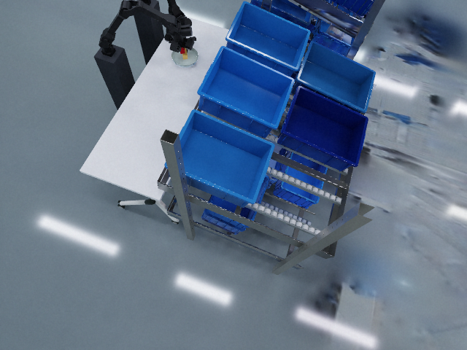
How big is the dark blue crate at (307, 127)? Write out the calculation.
True size ≈ 48.2 cm
Edge pixels: (286, 113), (362, 147)
Size in the image = sqrt((362 - 286)^2 + (147 - 113)^2) = 83 px
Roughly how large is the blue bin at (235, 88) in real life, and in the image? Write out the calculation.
True size ≈ 47.9 cm
Edge pixels: (205, 75), (284, 111)
Size in the image = sqrt((284 - 205)^2 + (111 - 75)^2) = 87 px
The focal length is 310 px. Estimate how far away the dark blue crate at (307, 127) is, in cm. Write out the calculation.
Depth = focal length * true size / size in the image = 310 * 48.2 / 83 = 180.0 cm
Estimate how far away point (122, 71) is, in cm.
210.6
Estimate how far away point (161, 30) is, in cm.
245.3
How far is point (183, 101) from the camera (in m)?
2.029
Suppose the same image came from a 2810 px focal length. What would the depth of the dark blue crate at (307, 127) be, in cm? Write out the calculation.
Depth = focal length * true size / size in the image = 2810 * 48.2 / 83 = 1631.8 cm
